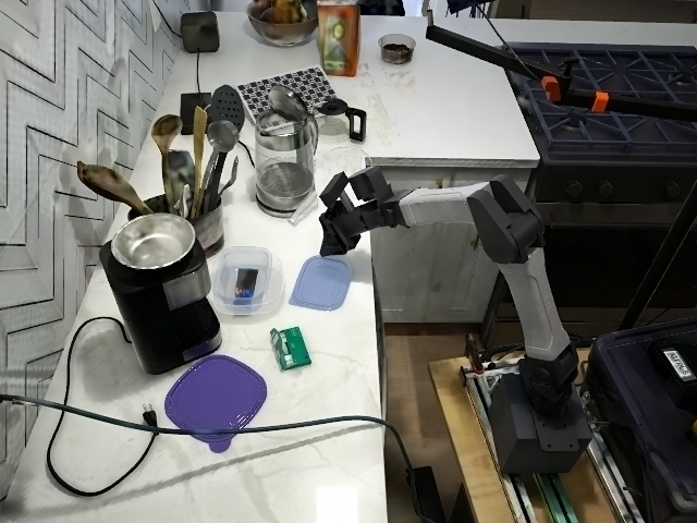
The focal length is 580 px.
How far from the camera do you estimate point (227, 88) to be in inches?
50.30

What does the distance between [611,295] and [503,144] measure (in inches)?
29.10

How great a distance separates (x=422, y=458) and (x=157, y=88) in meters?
1.488

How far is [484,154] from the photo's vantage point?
5.547ft

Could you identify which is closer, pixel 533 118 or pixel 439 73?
pixel 533 118

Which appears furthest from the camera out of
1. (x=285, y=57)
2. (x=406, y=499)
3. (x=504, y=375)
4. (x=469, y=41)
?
(x=285, y=57)

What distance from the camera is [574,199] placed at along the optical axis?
1.735m

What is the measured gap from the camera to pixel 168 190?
130.1cm

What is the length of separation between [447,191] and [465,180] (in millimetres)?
768

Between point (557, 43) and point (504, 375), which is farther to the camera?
point (557, 43)

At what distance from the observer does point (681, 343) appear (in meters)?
1.150

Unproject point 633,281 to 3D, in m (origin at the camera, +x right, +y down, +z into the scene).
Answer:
(0.980, 0.069, 2.005)

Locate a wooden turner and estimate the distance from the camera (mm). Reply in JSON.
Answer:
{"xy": [199, 143], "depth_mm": 1264}

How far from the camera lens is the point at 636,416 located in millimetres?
1088

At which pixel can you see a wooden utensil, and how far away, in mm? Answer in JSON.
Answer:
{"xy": [81, 168], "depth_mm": 1143}

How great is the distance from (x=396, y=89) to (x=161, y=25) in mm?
776

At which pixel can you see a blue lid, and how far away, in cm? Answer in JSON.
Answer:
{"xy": [321, 287], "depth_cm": 130.9}

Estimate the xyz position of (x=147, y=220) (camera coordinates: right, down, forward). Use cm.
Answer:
(-35.8, -7.3, 103.8)

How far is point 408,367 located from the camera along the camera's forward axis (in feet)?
7.404

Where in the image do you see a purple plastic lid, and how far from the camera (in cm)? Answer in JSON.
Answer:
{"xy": [230, 398], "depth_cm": 110.4}

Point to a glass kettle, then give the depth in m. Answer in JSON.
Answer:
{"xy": [284, 132], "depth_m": 1.461}

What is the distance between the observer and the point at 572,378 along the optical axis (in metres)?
1.073
